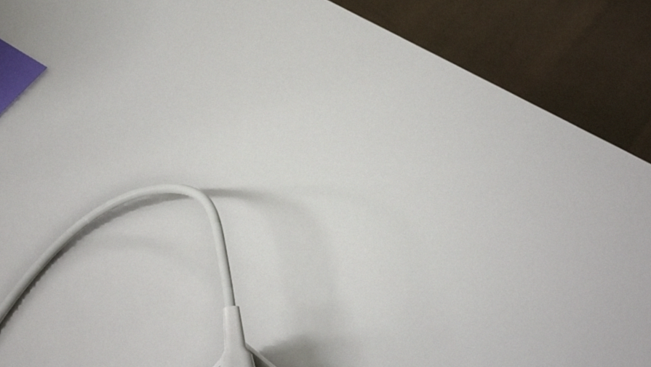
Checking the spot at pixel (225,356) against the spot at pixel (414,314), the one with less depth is the spot at pixel (225,356).
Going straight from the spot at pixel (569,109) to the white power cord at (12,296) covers 116.2 cm.
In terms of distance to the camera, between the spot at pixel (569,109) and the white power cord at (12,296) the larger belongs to the spot at pixel (569,109).
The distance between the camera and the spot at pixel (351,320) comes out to 48.4 cm.
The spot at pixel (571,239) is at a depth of 52.2 cm.
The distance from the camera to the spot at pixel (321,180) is 52.3 cm.
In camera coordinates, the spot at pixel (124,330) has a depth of 46.8 cm.
